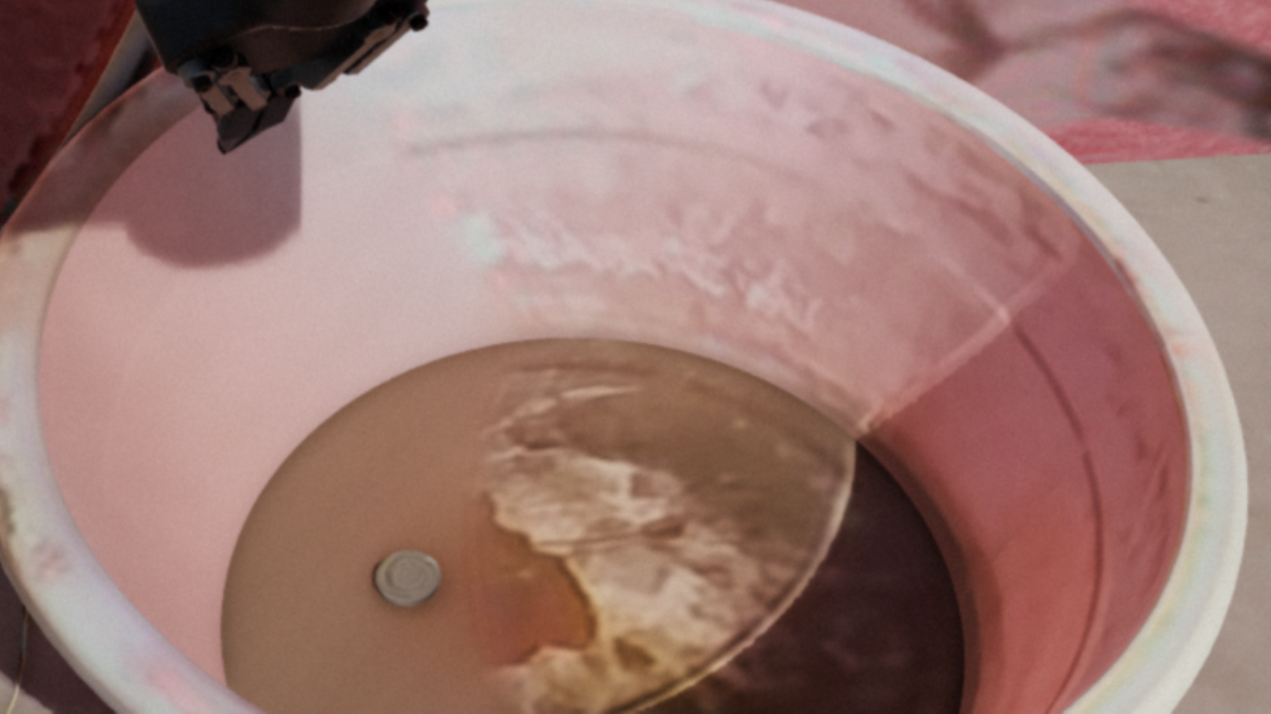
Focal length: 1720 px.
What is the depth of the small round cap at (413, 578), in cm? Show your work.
Physical size ≈ 2.8 cm
Edges: (374, 578), (440, 578)
Apparent size = 440 - 374 = 66 px
Depth = focal length * physical size / apparent size = 1720 * 2.8 / 66 = 73.0 cm
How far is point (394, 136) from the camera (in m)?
0.804
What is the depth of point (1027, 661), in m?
0.718
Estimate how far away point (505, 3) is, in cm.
80.2
